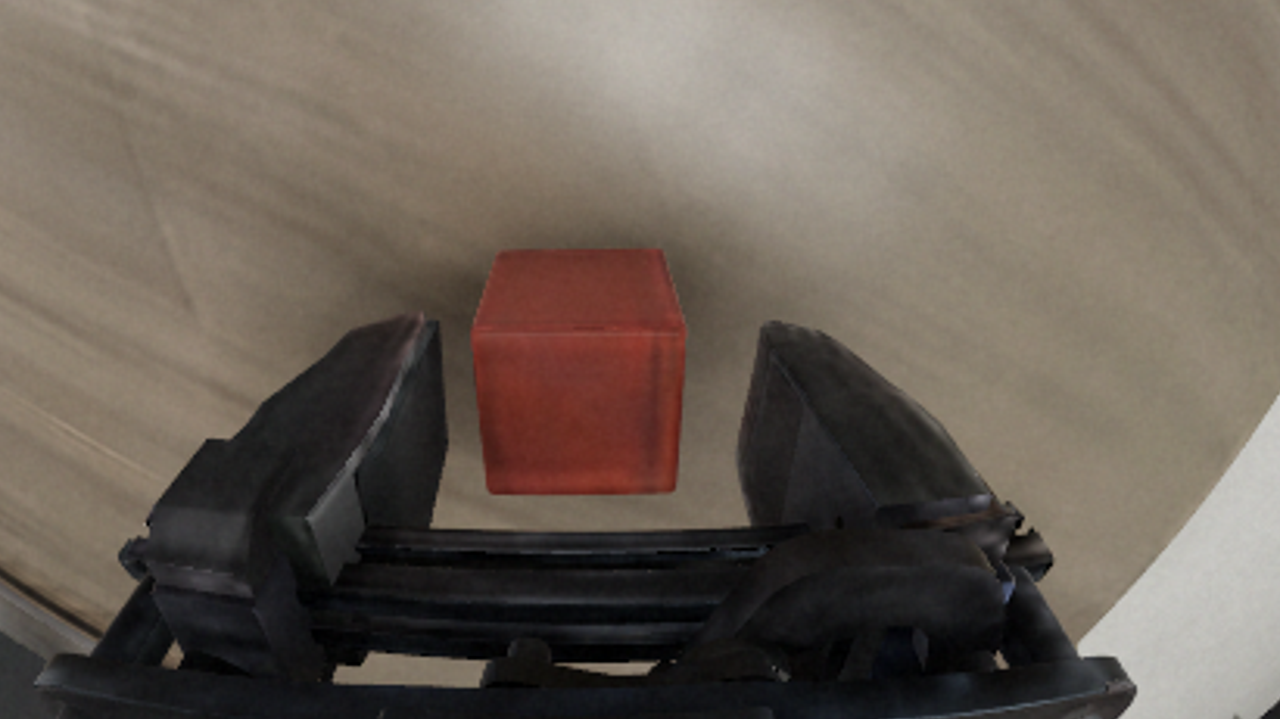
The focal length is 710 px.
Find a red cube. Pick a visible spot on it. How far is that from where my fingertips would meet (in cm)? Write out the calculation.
Where the fingertips would meet: pixel (593, 385), depth ≈ 10.6 cm
Red cube: pixel (580, 312), depth ≈ 9.6 cm
Ahead = object depth - fingertip depth = 9.6 - 10.6 = -1.0 cm
Right of the fingertips ≈ -0.2 cm
Down from the fingertips ≈ -1.1 cm
Total distance = sqrt(ahead^2 + right^2 + down^2) = sqrt((-1.0)^2 + (-0.2)^2 + (-1.1)^2) = 1.5 cm
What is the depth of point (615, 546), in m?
0.07
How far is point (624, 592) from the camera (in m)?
0.06
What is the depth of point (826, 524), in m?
0.07
